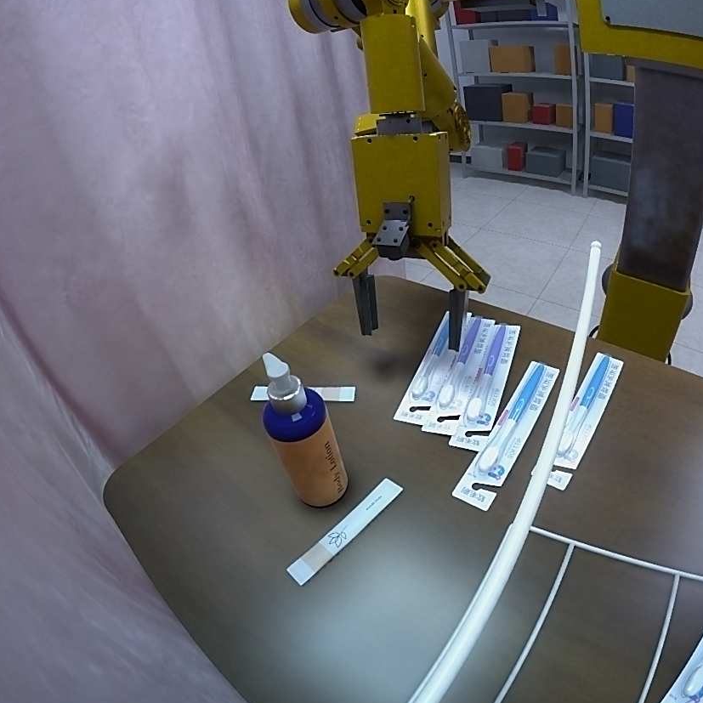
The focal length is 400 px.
what depth is the white strip packet at [378, 498] at
39.5 cm
What's the camera's distance to the blue orange pump bottle at [318, 465]?
34.8 cm
From where the camera sits, does the white wire rack at [485, 604] lie nearer than the blue toothbrush packet at [434, 366]?
Yes
what depth is the spot at pixel [400, 693] at
24.6 cm
farther from camera: the spot at pixel [536, 315] or the spot at pixel [400, 109]?
The spot at pixel [536, 315]
Would the spot at pixel [394, 496] be farther from the viewpoint than the spot at pixel [274, 385]?
Yes
Let me know the depth of the spot at pixel [425, 444].
44.1 cm
